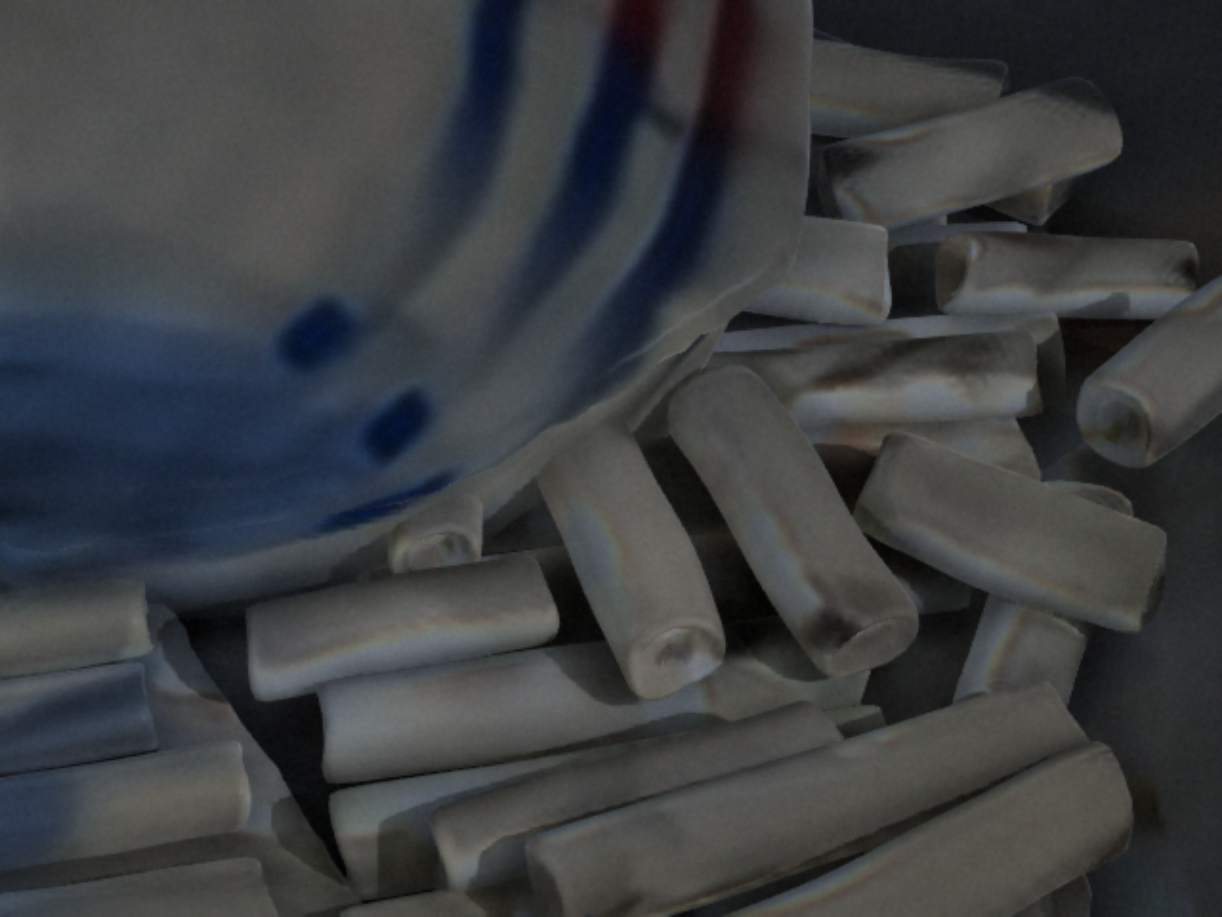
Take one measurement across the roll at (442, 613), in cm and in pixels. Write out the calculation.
Actual span: about 5.2 cm
Opposite edges: (248, 655), (549, 591)
Span in pixels = sqrt((549 - 248)^2 + (655 - 591)^2) = 308 px
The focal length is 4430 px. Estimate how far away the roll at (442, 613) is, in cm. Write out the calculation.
Depth = focal length * actual span / span in pixels = 4430 * 5.2 / 308 = 74.8 cm
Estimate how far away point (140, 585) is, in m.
0.772
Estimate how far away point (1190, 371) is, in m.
0.777
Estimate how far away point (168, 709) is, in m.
0.764
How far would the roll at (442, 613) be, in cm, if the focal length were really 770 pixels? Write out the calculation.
Depth = focal length * actual span / span in pixels = 770 * 5.2 / 308 = 13.0 cm
